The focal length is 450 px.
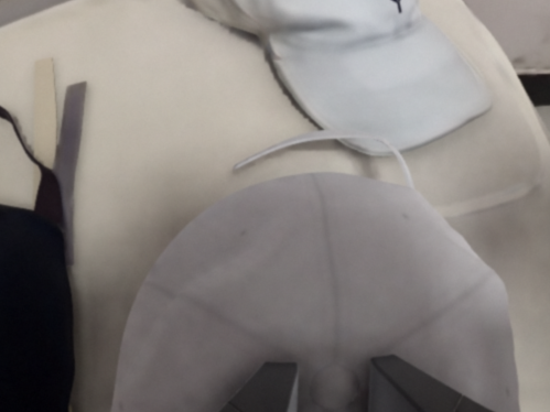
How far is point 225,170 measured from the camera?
0.985 feet

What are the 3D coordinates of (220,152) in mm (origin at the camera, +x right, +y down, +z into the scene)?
(-37, -37, 306)

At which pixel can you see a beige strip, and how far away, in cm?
(45,115), 32.2 cm

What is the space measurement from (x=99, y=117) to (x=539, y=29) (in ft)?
2.548

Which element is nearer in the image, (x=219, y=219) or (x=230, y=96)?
(x=219, y=219)

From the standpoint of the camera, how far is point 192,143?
1.015 feet

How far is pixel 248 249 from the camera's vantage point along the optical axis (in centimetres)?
12.1

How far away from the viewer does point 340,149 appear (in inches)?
12.07

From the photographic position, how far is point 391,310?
101 mm

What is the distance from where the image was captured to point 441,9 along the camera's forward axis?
372 mm

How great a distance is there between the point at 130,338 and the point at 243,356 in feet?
0.235

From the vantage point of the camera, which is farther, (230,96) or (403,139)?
(230,96)

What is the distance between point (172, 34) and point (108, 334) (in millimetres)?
244

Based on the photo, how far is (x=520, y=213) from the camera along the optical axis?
288mm

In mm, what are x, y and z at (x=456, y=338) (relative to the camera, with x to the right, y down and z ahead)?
(47, 33, 105)

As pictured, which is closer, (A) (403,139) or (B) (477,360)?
(B) (477,360)

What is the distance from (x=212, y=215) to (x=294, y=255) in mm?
55

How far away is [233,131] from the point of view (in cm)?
31.3
